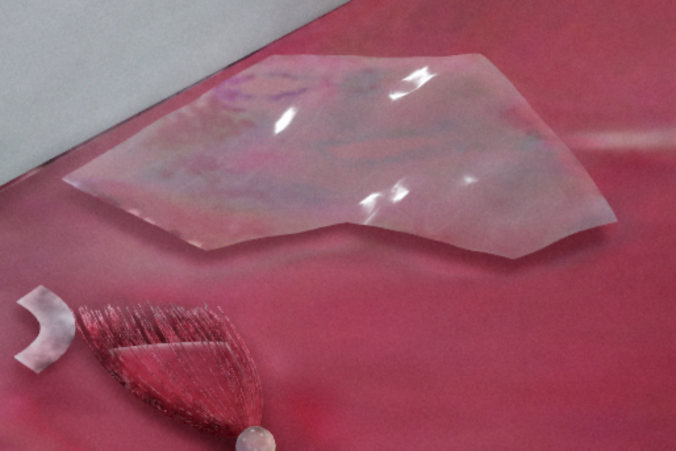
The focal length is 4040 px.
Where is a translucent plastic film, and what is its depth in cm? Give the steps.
Location: (328, 118)
Opposite edges: (115, 146), (577, 158)
Size in the image = √((577 - 115)² + (158 - 146)²) = 462 px
Real size ≈ 12.5 cm
Distance from the camera = focal length · real size / size in the image = 4040 · 12.5 / 462 = 109.3 cm
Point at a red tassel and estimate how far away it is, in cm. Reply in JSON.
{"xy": [212, 403], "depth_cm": 101.9}
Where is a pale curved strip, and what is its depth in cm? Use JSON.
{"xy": [45, 350], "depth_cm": 103.8}
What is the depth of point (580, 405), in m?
1.02
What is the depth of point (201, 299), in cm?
105.5
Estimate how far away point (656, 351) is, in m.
1.03
